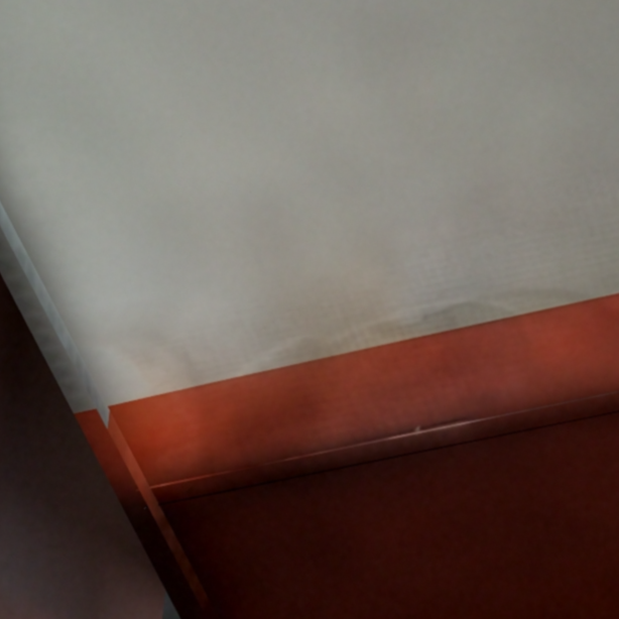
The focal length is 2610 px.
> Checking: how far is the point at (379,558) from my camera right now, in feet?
13.5 feet
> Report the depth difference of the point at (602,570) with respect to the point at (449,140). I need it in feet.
1.9 feet
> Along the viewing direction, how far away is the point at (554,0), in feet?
11.1 feet
